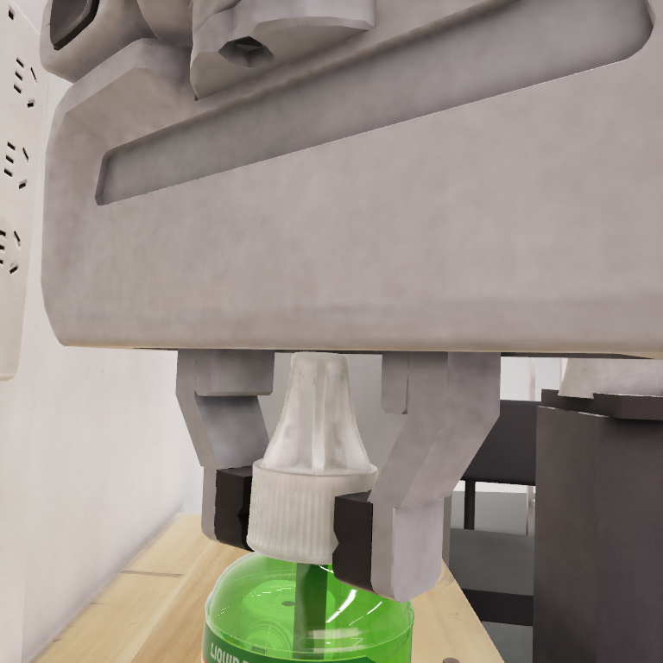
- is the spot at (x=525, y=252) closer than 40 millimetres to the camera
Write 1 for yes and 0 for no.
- 0
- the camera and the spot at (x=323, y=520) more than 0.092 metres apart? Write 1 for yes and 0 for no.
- 1
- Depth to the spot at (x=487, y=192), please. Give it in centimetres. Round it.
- About 9 centimetres from the camera.
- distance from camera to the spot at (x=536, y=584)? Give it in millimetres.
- It's roughly 599 millimetres from the lens.
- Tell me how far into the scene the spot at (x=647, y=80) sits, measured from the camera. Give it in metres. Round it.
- 0.08 metres or so.
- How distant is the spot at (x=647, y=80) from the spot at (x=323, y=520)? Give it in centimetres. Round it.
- I get 9 centimetres.
